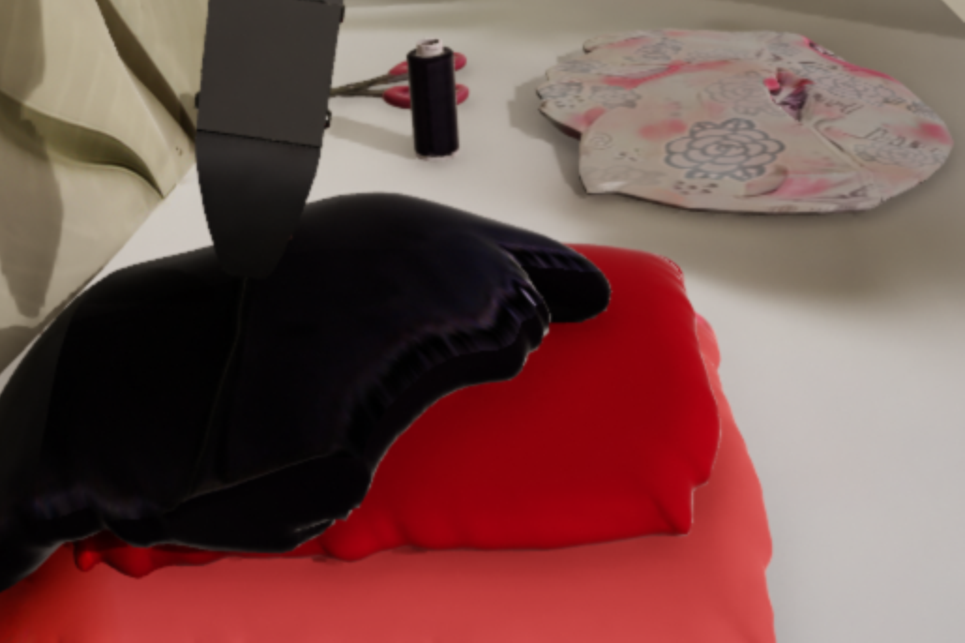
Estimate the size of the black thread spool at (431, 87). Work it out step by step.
Physical span ~ 6.1 cm
Edges: (429, 37), (436, 160)
Span in pixels = sqrt((436 - 429)**2 + (160 - 37)**2) = 123 px
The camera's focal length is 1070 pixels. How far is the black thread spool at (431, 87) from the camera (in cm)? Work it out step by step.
Distance from the camera = focal length * physical span / span in pixels = 1070 * 6.1 / 123 = 53.1 cm
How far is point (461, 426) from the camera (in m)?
0.28
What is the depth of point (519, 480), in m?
0.26
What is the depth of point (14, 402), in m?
0.30
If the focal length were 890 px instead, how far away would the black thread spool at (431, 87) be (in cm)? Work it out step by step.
Distance from the camera = focal length * physical span / span in pixels = 890 * 6.1 / 123 = 44.1 cm
